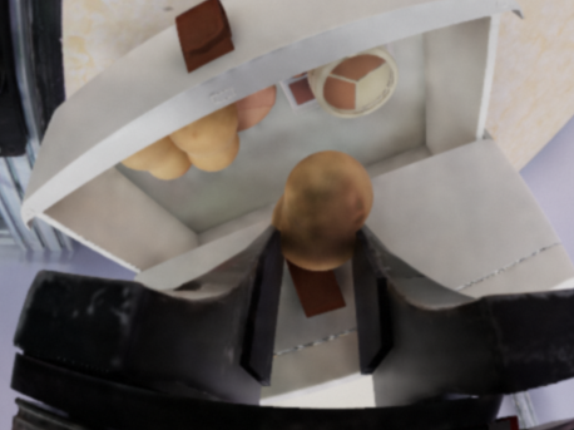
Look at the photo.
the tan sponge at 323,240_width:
3.2 centimeters
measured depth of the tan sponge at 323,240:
12.6 centimeters
